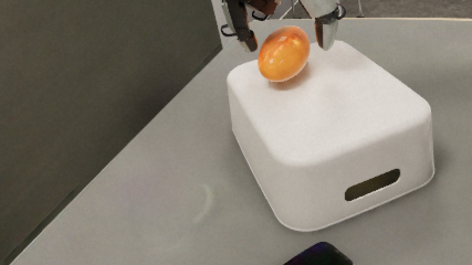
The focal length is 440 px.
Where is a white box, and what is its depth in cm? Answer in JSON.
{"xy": [338, 139], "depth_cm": 42.8}
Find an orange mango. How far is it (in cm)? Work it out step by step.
Location: (289, 44)
Endpoints: (267, 37), (300, 71)
Span in the image = sqrt((300 - 267)^2 + (71 - 37)^2) = 47 px
True span ≈ 6.1 cm
Depth = focal length * true span / span in the image = 440 * 6.1 / 47 = 57.1 cm
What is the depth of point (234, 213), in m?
0.501
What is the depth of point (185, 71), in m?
1.105
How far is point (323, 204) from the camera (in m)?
0.434
